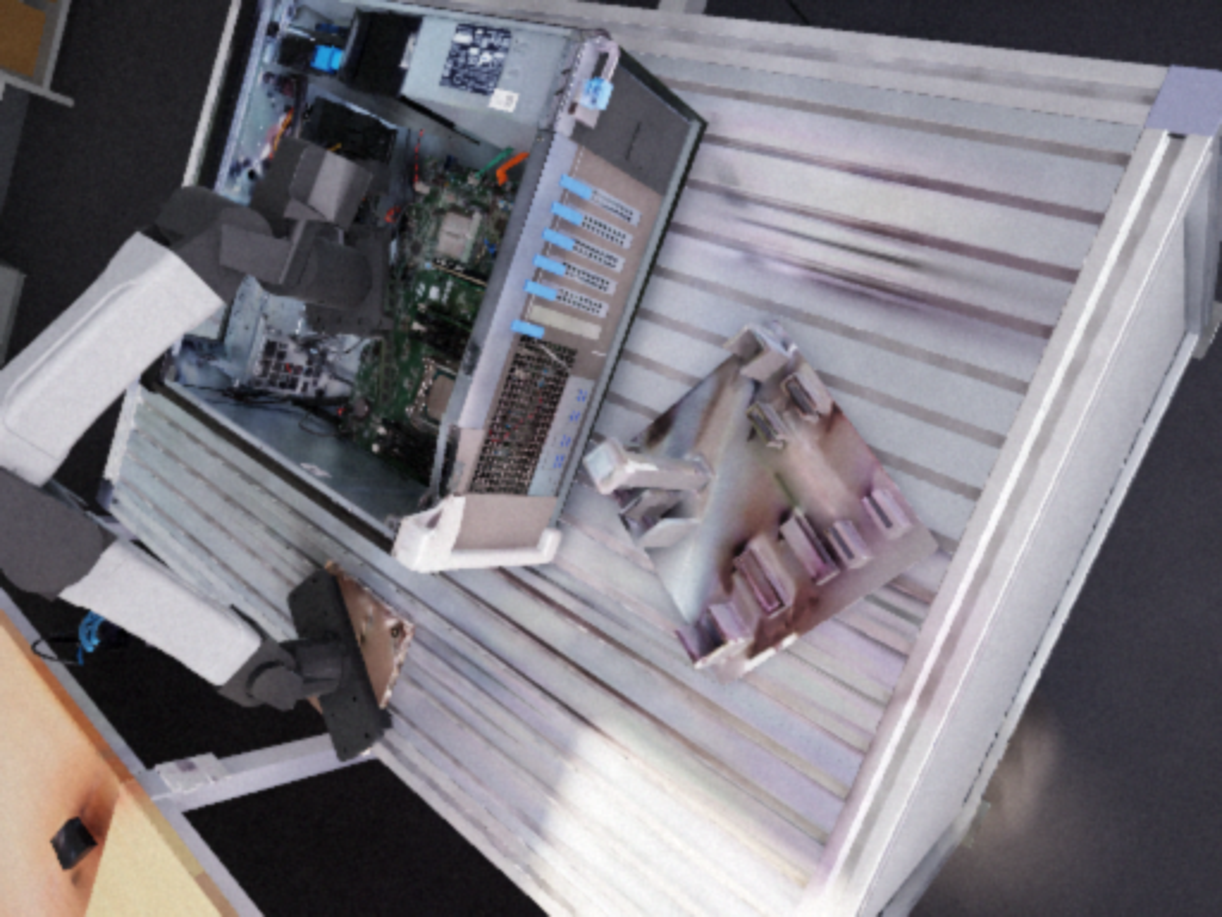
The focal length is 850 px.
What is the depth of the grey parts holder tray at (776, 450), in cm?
70.6
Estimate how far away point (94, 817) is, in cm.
138.2
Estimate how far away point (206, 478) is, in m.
1.151
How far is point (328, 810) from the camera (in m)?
2.197
